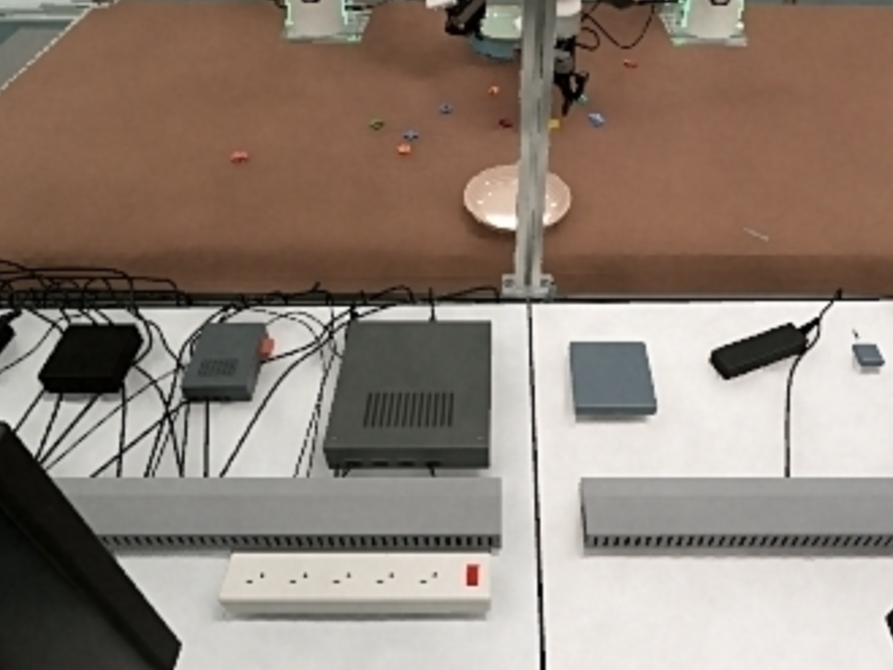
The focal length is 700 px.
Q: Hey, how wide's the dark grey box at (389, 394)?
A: 21.2 centimetres.
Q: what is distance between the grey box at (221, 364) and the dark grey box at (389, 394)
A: 25.3 centimetres.
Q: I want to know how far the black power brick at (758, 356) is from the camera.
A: 103.2 centimetres.
